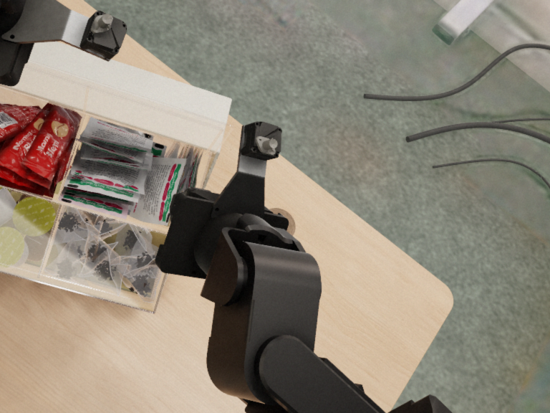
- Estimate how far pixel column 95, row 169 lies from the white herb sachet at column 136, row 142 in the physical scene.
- about 53 millimetres
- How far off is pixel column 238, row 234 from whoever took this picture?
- about 662 millimetres
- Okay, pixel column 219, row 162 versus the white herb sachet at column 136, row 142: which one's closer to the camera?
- the white herb sachet at column 136, row 142
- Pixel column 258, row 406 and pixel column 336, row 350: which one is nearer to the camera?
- pixel column 258, row 406
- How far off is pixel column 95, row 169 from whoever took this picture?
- about 866 millimetres
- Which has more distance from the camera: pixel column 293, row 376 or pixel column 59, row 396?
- pixel column 59, row 396
